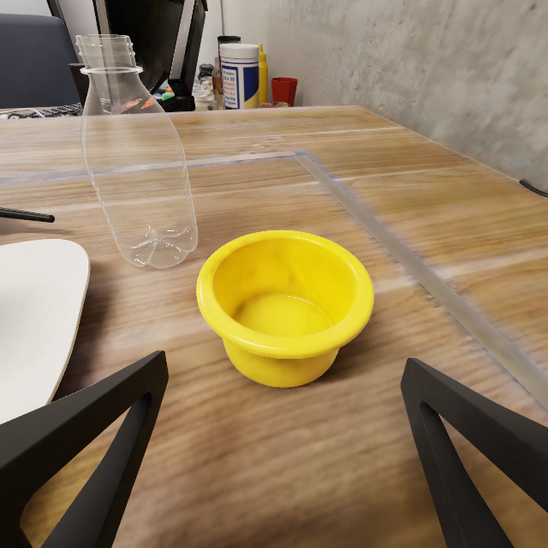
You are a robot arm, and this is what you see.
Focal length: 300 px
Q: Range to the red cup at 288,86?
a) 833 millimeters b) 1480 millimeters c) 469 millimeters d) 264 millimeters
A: a
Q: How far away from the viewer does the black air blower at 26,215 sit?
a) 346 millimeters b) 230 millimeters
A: b
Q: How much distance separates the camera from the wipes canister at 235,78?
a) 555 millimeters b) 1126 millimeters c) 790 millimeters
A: c
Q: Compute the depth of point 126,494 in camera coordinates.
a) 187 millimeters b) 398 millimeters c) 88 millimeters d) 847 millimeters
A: c
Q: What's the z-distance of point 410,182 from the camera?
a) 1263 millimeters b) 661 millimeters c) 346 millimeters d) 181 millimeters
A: c
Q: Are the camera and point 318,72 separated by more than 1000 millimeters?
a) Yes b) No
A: b
